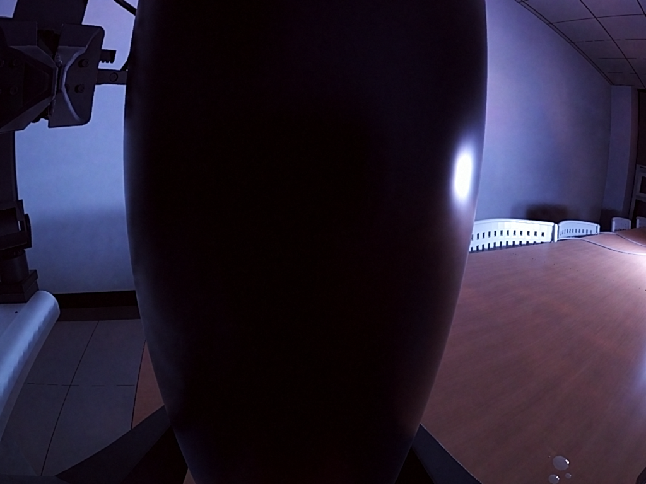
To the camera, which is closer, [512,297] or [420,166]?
[420,166]

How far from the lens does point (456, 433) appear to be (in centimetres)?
21.3

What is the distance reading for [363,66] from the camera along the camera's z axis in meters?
0.026

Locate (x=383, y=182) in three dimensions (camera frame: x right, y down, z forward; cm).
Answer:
(0.6, -0.6, 3.0)

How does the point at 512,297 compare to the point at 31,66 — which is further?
the point at 512,297

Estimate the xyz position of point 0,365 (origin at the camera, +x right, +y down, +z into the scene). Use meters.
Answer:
(-0.382, 0.147, 0.206)

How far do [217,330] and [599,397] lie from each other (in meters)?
0.400

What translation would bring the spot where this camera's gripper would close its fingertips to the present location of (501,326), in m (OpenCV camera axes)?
(0.261, 0.059, 0.283)

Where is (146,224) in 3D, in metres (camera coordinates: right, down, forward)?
(-0.022, -0.002, 0.034)

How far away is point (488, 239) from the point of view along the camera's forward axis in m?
0.812

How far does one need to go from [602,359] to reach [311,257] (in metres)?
0.473

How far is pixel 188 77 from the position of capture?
1.04 inches

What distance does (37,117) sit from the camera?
0.124 m

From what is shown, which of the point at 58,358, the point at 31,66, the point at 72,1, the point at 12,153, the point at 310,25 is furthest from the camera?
the point at 58,358

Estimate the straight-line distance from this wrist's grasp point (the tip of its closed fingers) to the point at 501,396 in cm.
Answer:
26.0

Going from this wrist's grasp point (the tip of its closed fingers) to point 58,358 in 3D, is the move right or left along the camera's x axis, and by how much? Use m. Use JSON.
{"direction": "left", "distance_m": 1.338}

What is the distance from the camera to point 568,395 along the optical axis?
23.3cm

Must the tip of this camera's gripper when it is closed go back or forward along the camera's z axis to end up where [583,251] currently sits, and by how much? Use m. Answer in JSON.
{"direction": "forward", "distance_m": 0.679}

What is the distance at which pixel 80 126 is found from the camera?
4.341ft

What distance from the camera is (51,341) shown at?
3.963 ft

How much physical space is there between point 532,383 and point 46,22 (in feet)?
1.688

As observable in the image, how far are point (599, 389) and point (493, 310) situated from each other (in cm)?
21.3

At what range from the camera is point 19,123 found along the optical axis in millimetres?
93

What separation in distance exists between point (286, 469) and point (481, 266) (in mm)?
666

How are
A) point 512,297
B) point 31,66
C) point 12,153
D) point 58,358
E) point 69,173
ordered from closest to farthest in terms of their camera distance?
point 31,66
point 12,153
point 512,297
point 58,358
point 69,173

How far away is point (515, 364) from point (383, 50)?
38.4 centimetres
